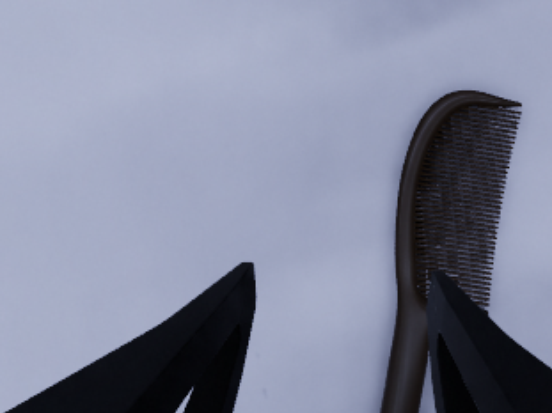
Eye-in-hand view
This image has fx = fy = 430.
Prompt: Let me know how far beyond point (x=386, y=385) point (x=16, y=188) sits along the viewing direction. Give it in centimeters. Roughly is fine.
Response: 3 cm

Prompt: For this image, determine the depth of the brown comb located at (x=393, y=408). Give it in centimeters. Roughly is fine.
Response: 21 cm

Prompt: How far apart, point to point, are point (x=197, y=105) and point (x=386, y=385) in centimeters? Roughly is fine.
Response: 16 cm

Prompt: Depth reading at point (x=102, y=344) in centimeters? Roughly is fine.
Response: 25 cm

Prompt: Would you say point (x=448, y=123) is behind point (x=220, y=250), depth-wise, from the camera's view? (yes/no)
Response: no

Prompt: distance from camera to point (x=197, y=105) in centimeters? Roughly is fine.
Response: 22 cm

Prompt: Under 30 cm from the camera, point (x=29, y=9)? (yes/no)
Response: yes

